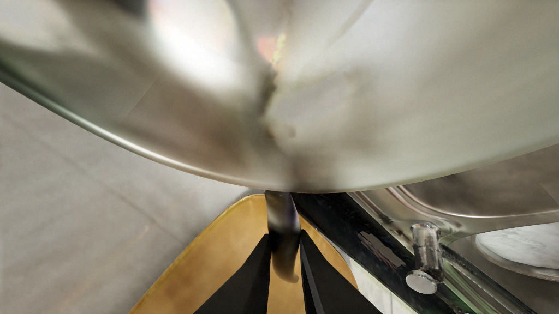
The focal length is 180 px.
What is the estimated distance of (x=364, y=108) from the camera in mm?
60

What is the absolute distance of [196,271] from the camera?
19.4 centimetres

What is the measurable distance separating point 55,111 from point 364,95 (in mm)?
111

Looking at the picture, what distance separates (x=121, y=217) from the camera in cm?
20.8

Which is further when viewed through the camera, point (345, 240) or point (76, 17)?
point (345, 240)

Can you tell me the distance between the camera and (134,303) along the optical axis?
184mm

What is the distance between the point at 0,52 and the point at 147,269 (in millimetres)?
227

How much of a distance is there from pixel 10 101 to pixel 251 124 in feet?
1.06

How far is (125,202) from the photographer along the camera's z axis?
0.22 metres

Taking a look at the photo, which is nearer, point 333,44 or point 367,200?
point 333,44

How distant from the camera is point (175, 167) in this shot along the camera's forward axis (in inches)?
3.11

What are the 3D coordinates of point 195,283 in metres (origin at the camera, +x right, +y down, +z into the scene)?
(-0.090, 0.137, 0.189)

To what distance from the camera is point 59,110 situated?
0.06 metres

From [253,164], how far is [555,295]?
0.80 metres

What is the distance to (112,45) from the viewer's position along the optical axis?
7.1 centimetres

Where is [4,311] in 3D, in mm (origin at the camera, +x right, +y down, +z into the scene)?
(-225, 126, 144)

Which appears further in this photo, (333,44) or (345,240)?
(345,240)
